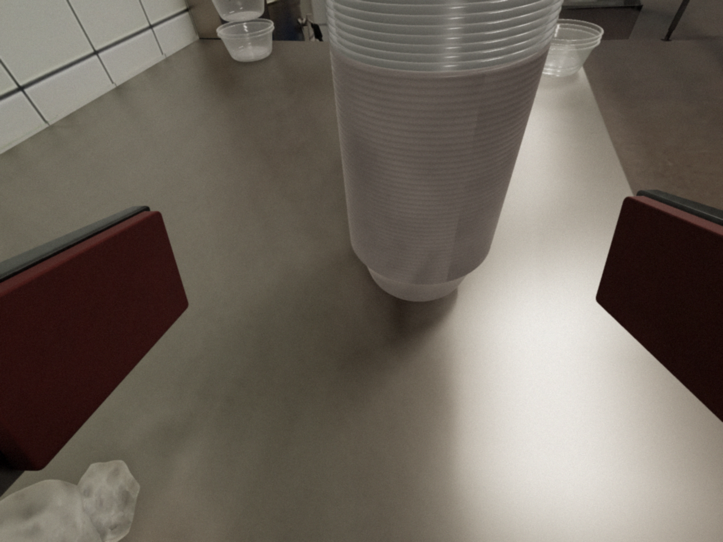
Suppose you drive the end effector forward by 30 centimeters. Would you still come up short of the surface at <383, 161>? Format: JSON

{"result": false}

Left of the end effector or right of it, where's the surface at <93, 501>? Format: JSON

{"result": "left"}

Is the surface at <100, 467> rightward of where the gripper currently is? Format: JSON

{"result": false}

